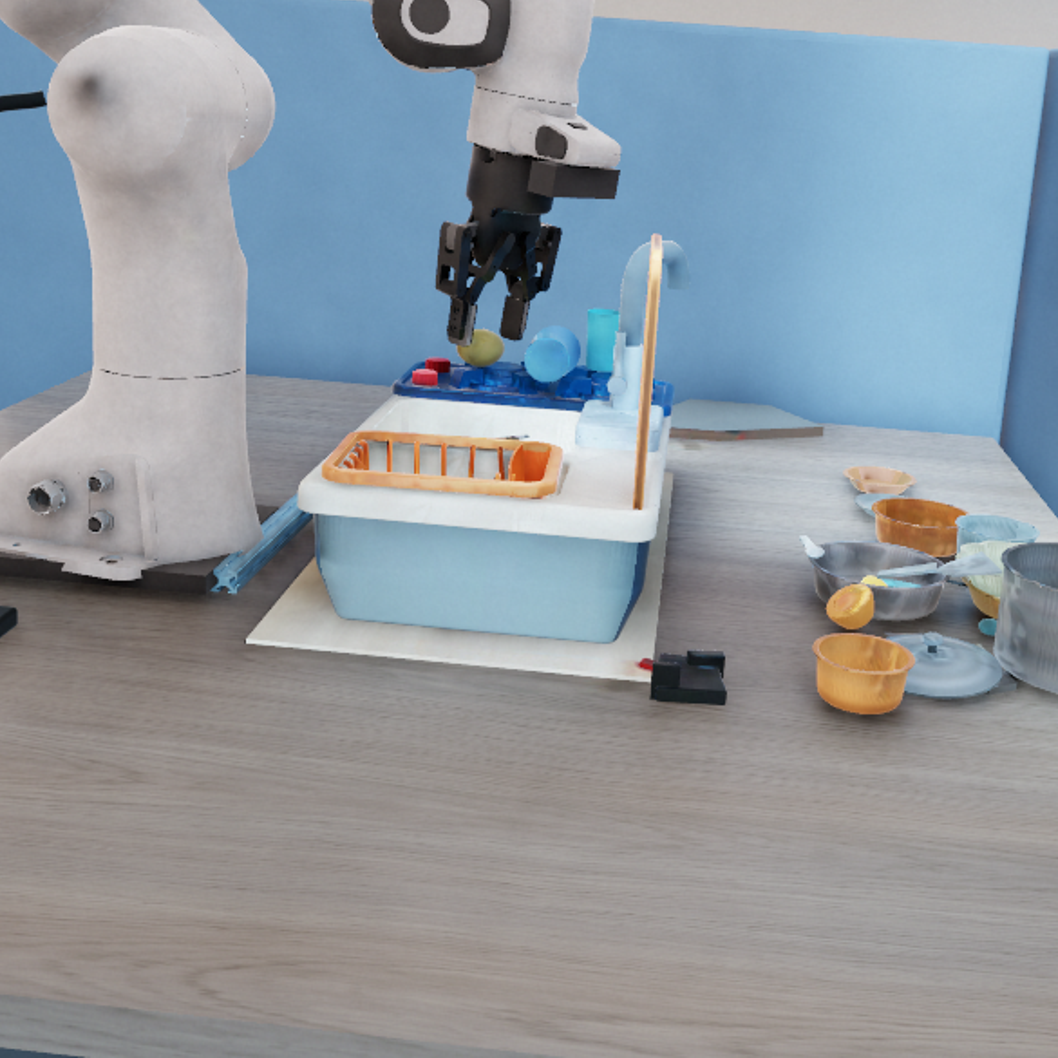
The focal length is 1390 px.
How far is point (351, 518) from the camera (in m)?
0.937
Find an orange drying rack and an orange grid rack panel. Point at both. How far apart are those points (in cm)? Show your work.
Orange drying rack: pixel (530, 467), depth ≈ 103.6 cm
Orange grid rack panel: pixel (641, 458), depth ≈ 91.5 cm
Difference in the image plane ≈ 8.1 cm
Depth difference = 103.6 - 91.5 = 12.1 cm
Total distance = sqrt(difference in the image plane^2 + depth difference^2) = sqrt(8.1^2 + 12.1^2) = 14.6 cm
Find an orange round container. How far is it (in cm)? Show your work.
Pixel: (870, 684)
Edge pixels: (817, 673), (907, 673)
Size in pixels = 907 - 817 = 90 px
True size ≈ 5.7 cm
Depth = focal length * true size / size in pixels = 1390 * 5.7 / 90 = 88.0 cm
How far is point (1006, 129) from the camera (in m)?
1.622
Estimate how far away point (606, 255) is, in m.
1.685
